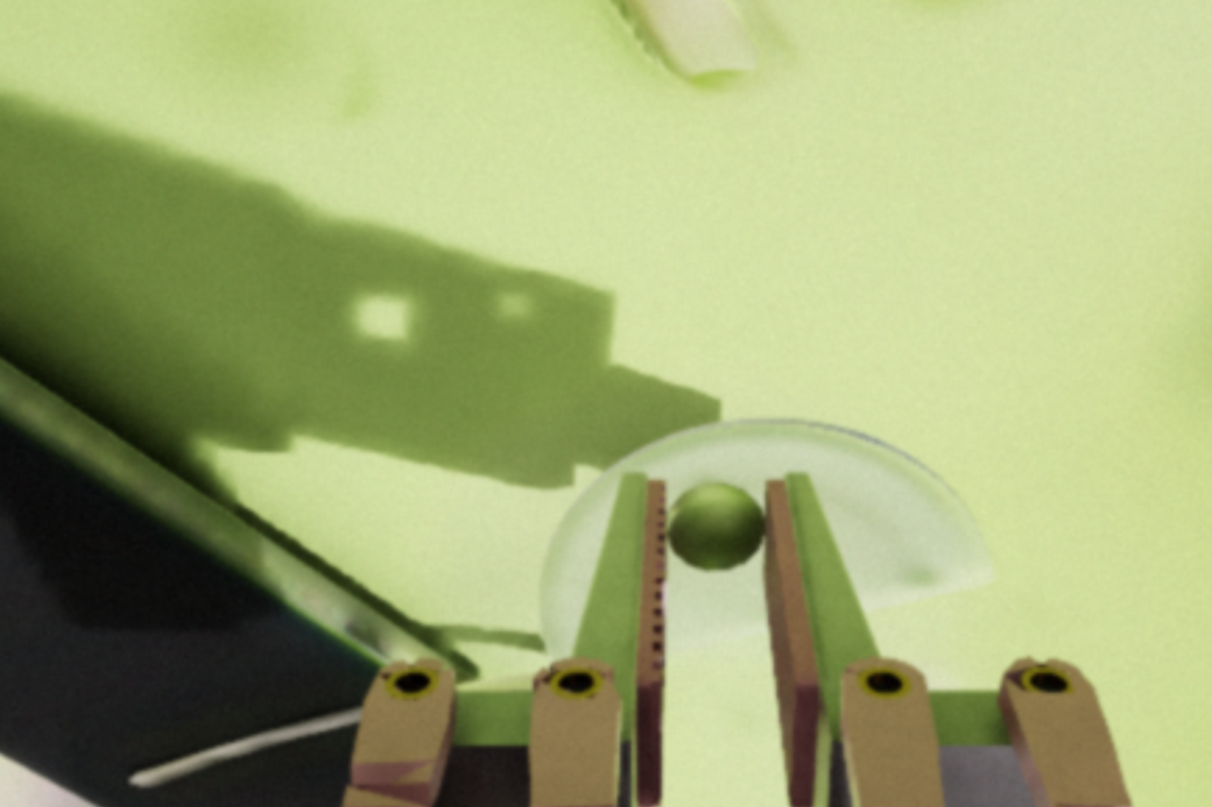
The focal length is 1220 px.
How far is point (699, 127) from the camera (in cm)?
19.0
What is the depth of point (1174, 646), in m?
0.247
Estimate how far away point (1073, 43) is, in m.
0.183
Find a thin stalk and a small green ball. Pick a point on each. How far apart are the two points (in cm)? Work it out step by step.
Thin stalk: pixel (208, 758), depth ≈ 23.8 cm
Small green ball: pixel (727, 540), depth ≈ 19.5 cm
Difference in the image plane ≈ 11.1 cm
Depth difference = 23.8 - 19.5 = 4.3 cm
Total distance = √(difference in the image plane² + depth difference²) = √(11.1² + 4.3²) = 11.9 cm
